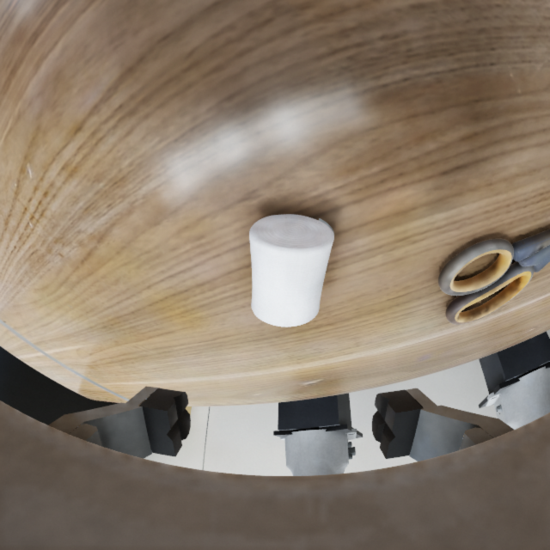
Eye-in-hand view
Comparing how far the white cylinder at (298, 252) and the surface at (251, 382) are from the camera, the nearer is the white cylinder at (298, 252).
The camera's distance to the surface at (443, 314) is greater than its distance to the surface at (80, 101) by 10 cm.
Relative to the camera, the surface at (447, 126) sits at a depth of 8 cm.
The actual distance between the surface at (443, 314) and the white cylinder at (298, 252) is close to 14 cm.
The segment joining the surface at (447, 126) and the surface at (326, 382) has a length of 26 cm.
